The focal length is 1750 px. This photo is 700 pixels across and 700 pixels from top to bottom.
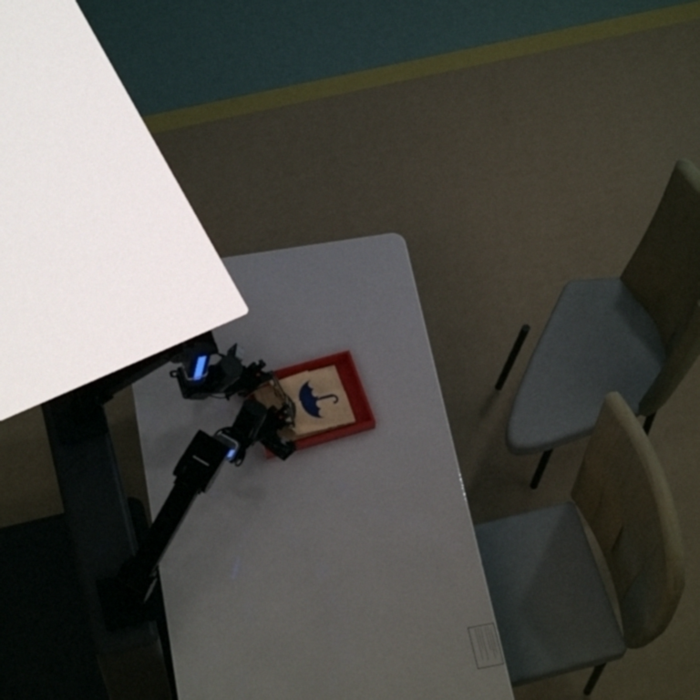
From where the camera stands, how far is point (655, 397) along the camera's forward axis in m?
4.725

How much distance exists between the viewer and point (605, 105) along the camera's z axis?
5.855 meters

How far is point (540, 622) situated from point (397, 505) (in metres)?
0.514

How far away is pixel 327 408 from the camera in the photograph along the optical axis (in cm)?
444.8

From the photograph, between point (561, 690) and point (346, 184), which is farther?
point (346, 184)

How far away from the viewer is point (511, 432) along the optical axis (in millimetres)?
4765

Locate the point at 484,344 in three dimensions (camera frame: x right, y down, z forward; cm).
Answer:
(41.6, -1.6, 541.6)

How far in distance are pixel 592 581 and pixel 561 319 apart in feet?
2.561

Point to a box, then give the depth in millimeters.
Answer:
(345, 362), 4535 millimeters

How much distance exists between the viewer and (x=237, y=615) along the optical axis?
13.813 ft

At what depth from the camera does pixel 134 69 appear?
5863 millimetres

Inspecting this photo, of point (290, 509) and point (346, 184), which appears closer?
point (290, 509)

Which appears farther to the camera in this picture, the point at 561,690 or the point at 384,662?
the point at 561,690

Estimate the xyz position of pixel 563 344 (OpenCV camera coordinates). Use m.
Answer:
(0.598, -0.014, 4.895)

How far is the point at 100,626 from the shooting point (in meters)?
4.011

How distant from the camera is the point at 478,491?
5.185 metres

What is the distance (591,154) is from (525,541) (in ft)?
5.435

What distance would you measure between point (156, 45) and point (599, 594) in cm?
251.7
